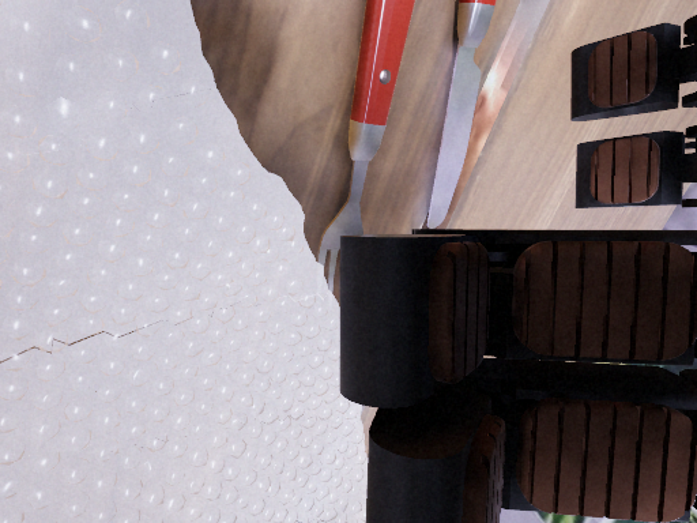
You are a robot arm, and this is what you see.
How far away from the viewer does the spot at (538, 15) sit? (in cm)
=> 19.2 centimetres.
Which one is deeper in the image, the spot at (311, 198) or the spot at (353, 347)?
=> The spot at (311, 198).
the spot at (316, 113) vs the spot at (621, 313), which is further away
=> The spot at (316, 113).
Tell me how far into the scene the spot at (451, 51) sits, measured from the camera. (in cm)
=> 17.6 centimetres.
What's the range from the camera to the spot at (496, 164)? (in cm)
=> 22.1 centimetres.
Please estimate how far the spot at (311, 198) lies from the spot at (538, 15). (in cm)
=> 13.5 centimetres.
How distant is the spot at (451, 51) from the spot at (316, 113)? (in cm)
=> 6.7 centimetres.
